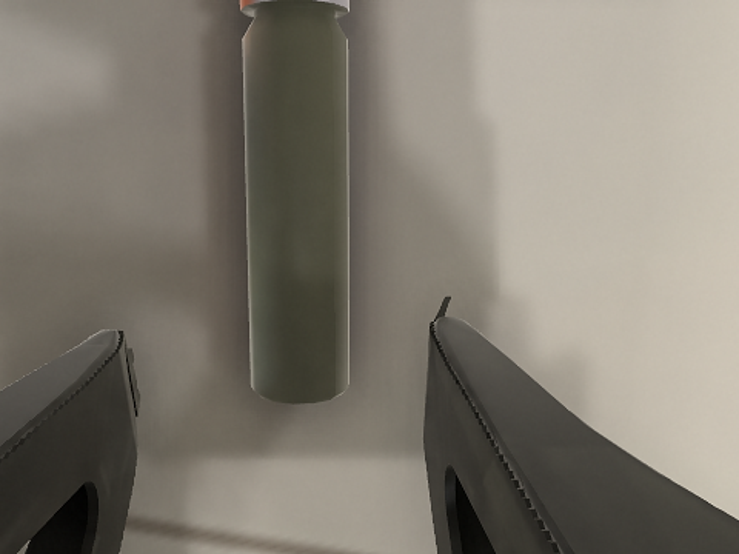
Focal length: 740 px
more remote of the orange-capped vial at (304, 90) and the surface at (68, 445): the orange-capped vial at (304, 90)
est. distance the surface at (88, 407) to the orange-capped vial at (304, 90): 2 inches
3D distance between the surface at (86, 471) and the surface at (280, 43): 2 inches
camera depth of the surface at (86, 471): 3 inches
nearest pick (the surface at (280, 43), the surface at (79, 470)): the surface at (79, 470)
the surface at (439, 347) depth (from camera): 3 inches
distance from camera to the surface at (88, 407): 3 inches
